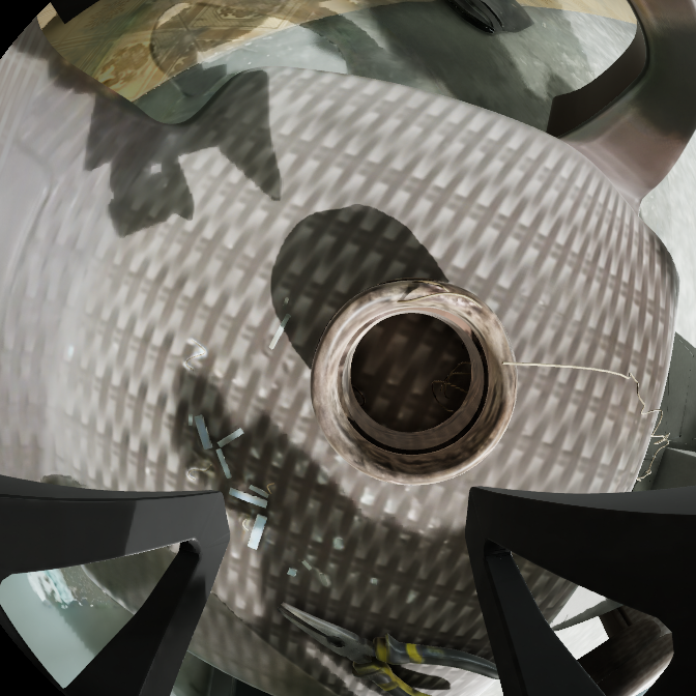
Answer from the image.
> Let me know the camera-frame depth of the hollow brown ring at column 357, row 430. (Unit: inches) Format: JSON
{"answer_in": 6}
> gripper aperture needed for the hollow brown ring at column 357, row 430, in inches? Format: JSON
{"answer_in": 4}
